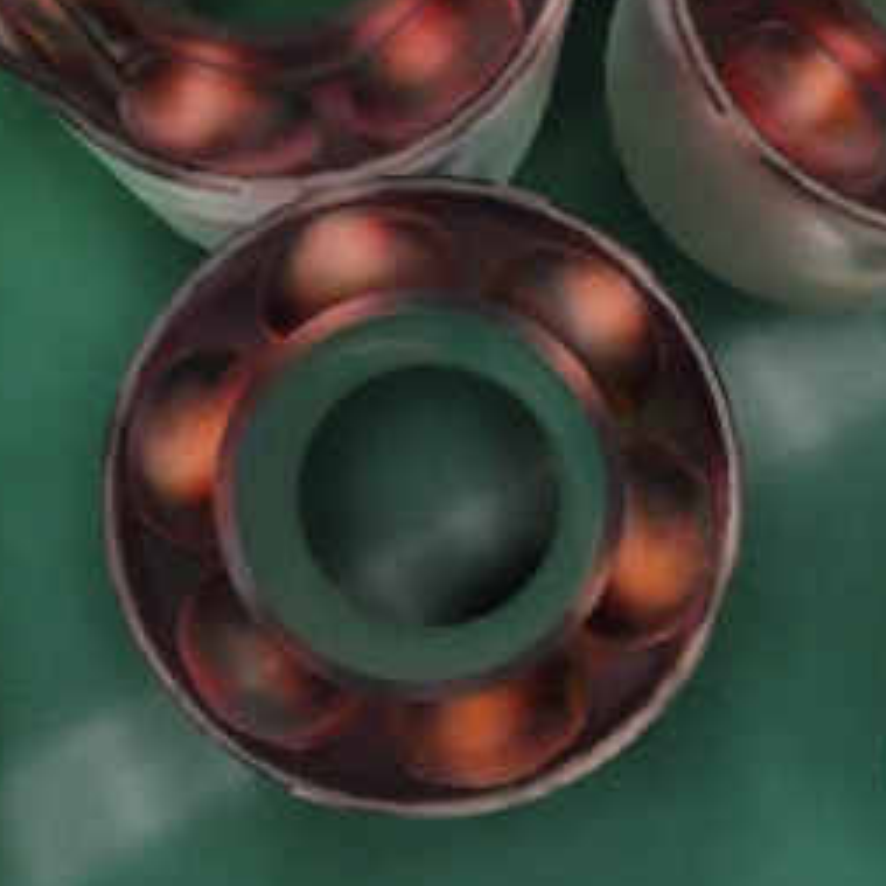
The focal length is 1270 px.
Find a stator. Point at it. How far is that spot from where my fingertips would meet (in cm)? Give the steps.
Where the fingertips would meet: at (441, 595), depth ≈ 8.1 cm
Stator: at (376, 730), depth ≈ 9.4 cm
Ahead = object depth − fingertip depth = 9.4 − 8.1 = 1.3 cm
Right of the fingertips ≈ -0.5 cm
Down from the fingertips ≈ 1.1 cm
Distance = √(ahead² + right² + down²) = √(1.3² + (-0.5)² + 1.1²) = 1.8 cm
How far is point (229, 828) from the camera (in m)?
0.12
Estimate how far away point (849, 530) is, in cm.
12.1
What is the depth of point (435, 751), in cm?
8.7
